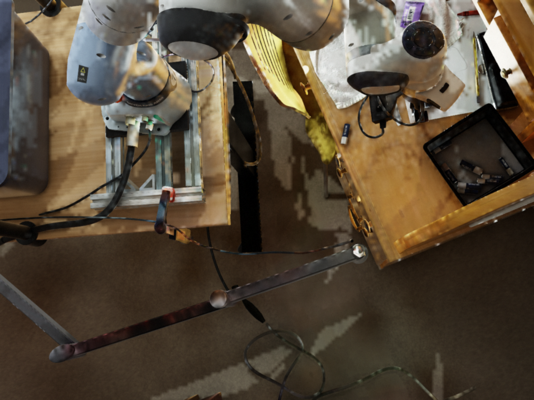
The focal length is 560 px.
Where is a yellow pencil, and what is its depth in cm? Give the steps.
Position in the image: (476, 62)
Edges: (473, 31), (478, 103)
Apparent size = sqrt((478 - 473)^2 + (103 - 31)^2) = 72 px
Real size ≈ 17.5 cm
Distance = focal length * real size / apparent size = 560 * 17.5 / 72 = 136.1 cm
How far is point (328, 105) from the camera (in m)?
1.34
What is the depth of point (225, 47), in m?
0.76
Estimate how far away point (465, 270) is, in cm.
197.4
